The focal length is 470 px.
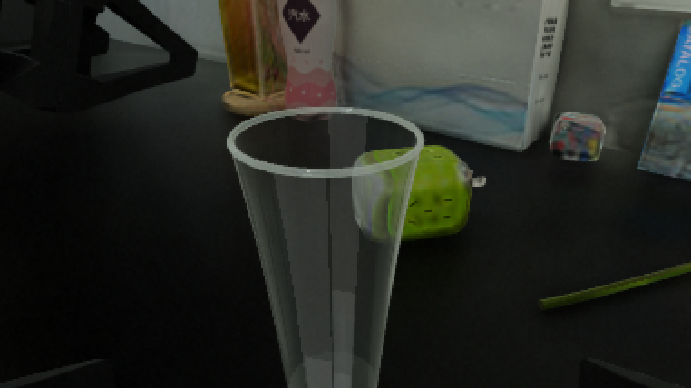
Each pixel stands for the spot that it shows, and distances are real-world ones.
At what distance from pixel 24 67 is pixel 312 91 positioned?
36.4 centimetres

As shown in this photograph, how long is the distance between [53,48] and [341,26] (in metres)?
0.41

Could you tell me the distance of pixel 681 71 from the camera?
0.42 m

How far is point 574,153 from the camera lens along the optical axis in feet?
1.51

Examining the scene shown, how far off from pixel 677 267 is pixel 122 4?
350 millimetres

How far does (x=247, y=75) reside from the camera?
1.980 ft

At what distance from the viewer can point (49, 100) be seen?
20.7 cm

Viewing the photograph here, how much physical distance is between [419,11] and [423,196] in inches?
10.53

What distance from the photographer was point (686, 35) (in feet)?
1.36

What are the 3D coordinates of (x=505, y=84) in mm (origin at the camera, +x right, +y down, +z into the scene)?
(163, -112, 466)

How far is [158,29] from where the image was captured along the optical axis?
9.69 inches

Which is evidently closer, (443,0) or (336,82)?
(443,0)

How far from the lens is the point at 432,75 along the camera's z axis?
0.51m

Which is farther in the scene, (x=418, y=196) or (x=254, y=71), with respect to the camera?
(x=254, y=71)

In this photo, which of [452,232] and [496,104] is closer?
[452,232]

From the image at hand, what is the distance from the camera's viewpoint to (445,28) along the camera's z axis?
479mm

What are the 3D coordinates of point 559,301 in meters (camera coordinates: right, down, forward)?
(0.124, 0.062, 0.262)
